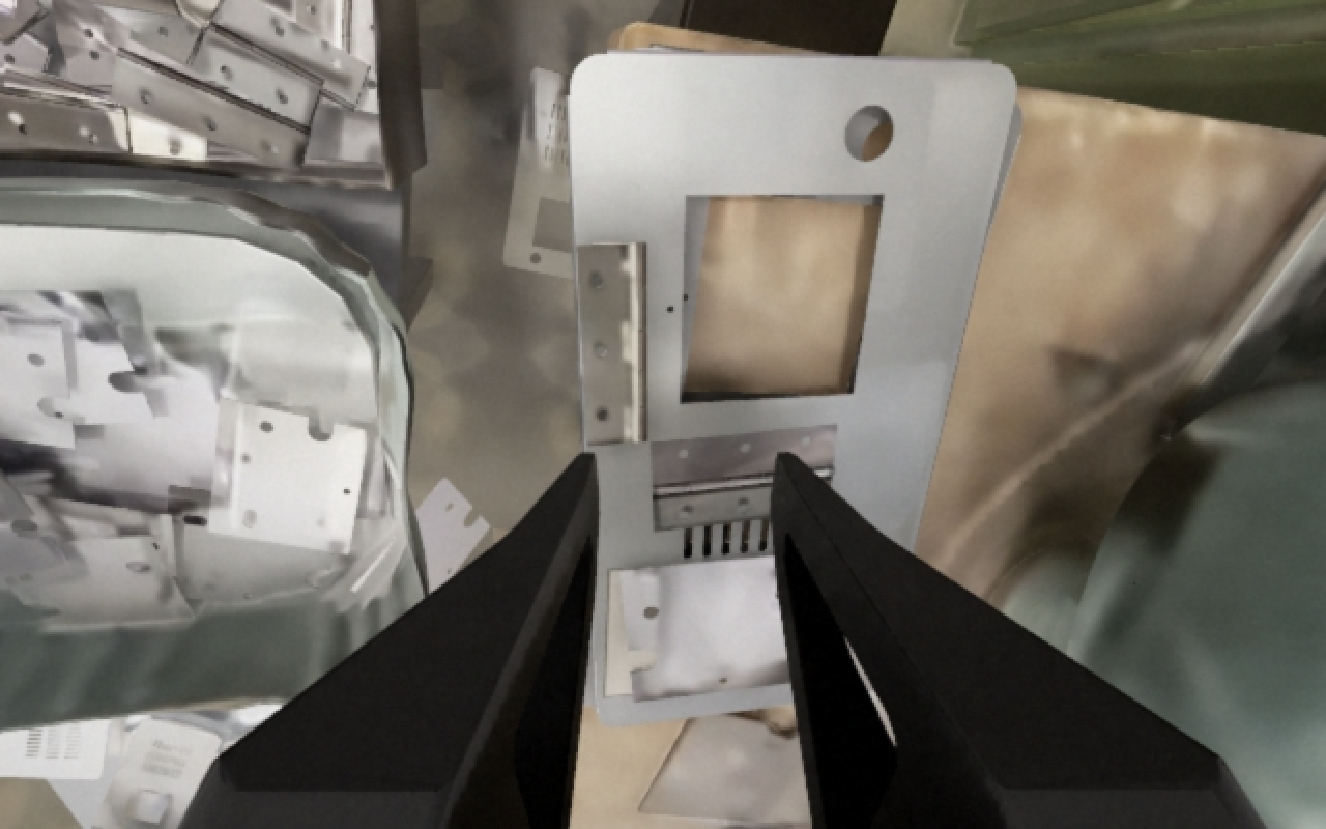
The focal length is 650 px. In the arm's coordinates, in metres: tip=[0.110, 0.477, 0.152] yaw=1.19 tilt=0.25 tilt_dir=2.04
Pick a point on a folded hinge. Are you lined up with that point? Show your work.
Folded hinge: at (622, 299)
Spot straight below the gripper: (623, 312)
Offset right in the picture ≈ 0.000 m
Offset up in the picture ≈ 0.004 m
Picture right, in the arm's axes = (cos(yaw), sin(yaw)) = (cos(1.19), sin(1.19)) = (0.372, 0.928)
Picture up, in the arm's axes = (-sin(yaw), cos(yaw)) = (-0.928, 0.372)
Move = offset right × picture right + offset up × picture up = 0.000 × (0.372, 0.928) + 0.004 × (-0.928, 0.372) = (-0.004, 0.001) m
Goal = tip + move = (0.110, 0.477) + (-0.004, 0.001) = (0.106, 0.478) m
Distance to move = √((-0.004)² + 0.001²) = 0.004 m
Lined up (within 0.02 m)? 0.004 < 0.02, so yes
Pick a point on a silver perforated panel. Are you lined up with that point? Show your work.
Silver perforated panel: at (798, 117)
Spot straight below the gripper: (623, 312)
Offset right in the picture ≈ 0.056 m
Offset up in the picture ≈ 0.058 m
Picture right, in the arm's axes = (cos(yaw), sin(yaw)) = (cos(1.19), sin(1.19)) = (0.372, 0.928)
Picture up, in the arm's axes = (-sin(yaw), cos(yaw)) = (-0.928, 0.372)
Move = offset right × picture right + offset up × picture up = 0.056 × (0.372, 0.928) + 0.058 × (-0.928, 0.372) = (-0.033, 0.074) m
Goal = tip + move = (0.110, 0.477) + (-0.033, 0.074) = (0.077, 0.551) m
Distance to move = √((-0.033)² + 0.074²) = 0.081 m
Lined up (within 0.02 m)? 0.081 ≥ 0.02, so no
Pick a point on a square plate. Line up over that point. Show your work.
Square plate: at (724, 610)
Spot straight below the gripper: (623, 312)
Offset right in the picture ≈ 0.040 m
Offset up in the picture ≈ -0.132 m
Picture right, in the arm's axes = (cos(yaw), sin(yaw)) = (cos(1.19), sin(1.19)) = (0.372, 0.928)
Picture up, in the arm's axes = (-sin(yaw), cos(yaw)) = (-0.928, 0.372)
Move = offset right × picture right + offset up × picture up = 0.040 × (0.372, 0.928) + (-0.132) × (-0.928, 0.372) = (0.137, -0.012) m
Goal = tip + move = (0.110, 0.477) + (0.137, -0.012) = (0.247, 0.465) m
Distance to move = √(0.137² + (-0.012)²) = 0.138 m
Lined up before moving (within 0.02 m)? 0.138 ≥ 0.02, so no
